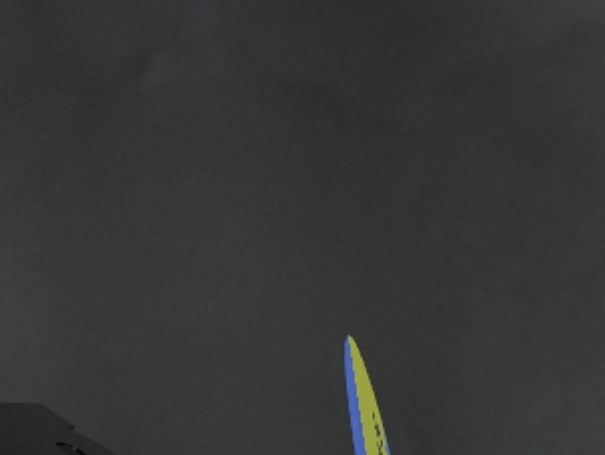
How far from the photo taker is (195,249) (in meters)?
0.19

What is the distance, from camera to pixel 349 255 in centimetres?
17.9

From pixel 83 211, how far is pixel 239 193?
0.081 ft

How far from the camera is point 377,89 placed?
0.557 ft

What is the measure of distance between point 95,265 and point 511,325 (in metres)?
0.06

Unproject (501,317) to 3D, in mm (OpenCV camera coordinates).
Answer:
(26, 12, 174)

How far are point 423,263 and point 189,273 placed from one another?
1.37 inches

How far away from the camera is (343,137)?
0.570 ft

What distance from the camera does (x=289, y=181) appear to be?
0.586 feet

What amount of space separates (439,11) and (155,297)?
6.0 centimetres

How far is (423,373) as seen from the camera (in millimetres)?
181

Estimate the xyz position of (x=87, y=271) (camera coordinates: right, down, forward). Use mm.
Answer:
(-31, 6, 195)

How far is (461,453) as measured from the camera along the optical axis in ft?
0.60

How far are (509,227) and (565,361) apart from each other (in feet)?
0.07

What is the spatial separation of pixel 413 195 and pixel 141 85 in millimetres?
40

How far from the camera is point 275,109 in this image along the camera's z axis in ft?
0.58

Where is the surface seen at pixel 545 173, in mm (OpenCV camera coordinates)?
(31, -7, 165)

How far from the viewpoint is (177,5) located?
0.18 meters
